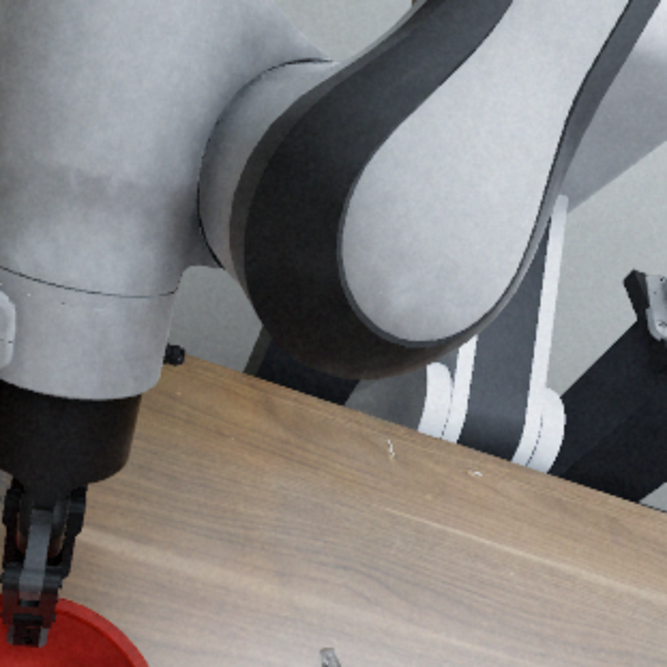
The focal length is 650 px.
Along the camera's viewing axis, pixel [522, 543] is 61 cm out.
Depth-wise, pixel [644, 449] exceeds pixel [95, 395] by 76 cm.
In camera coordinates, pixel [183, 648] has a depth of 41 cm.
